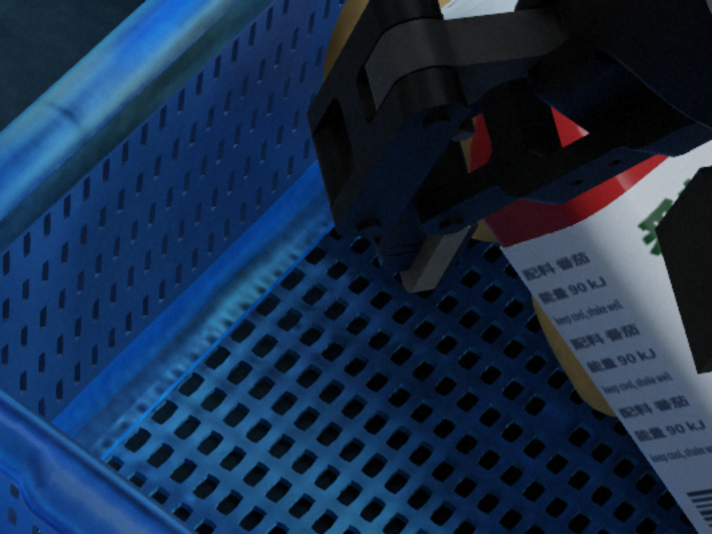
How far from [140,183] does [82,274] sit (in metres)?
0.027

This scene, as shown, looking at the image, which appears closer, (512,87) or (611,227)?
(512,87)

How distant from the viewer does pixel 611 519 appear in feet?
2.770

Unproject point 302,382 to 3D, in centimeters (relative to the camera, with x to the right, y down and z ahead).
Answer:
(-1.4, 3.1, 85.5)

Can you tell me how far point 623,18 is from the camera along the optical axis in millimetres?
531

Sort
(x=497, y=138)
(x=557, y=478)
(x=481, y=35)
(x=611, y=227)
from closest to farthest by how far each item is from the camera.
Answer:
1. (x=481, y=35)
2. (x=497, y=138)
3. (x=611, y=227)
4. (x=557, y=478)

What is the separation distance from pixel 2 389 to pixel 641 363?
15.7 centimetres

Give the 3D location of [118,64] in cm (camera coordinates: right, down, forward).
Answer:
(-5.7, -4.9, 76.2)

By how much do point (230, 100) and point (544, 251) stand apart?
0.323ft

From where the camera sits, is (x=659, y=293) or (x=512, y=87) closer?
(x=512, y=87)

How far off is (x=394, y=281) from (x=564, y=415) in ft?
0.199

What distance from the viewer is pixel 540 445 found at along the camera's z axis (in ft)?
2.829

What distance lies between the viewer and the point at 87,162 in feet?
2.472

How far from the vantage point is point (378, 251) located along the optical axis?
2.083 feet

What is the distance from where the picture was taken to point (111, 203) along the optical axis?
777 mm

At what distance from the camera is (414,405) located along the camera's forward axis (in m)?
0.852

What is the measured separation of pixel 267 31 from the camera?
0.808 metres
